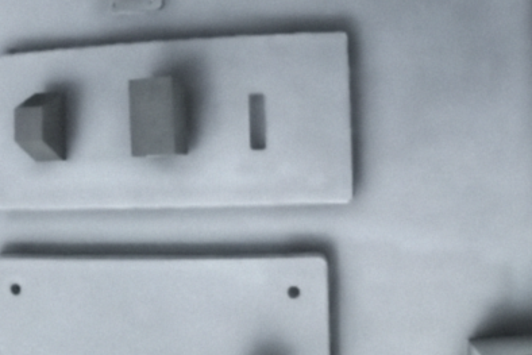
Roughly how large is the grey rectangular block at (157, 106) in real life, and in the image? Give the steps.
Actual size: about 2.1 cm
Opposite edges: (156, 77), (159, 156)
Apparent size = sqrt((159 - 156)^2 + (156 - 77)^2) = 79 px
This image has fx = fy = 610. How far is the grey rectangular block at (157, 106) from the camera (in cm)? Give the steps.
Depth = focal length * actual size / apparent size = 610 * 2.1 / 79 = 16.2 cm
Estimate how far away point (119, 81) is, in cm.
17.5
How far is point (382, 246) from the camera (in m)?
0.18
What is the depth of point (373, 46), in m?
0.18
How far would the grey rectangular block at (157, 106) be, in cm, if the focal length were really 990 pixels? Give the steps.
Depth = focal length * actual size / apparent size = 990 * 2.1 / 79 = 26.3 cm
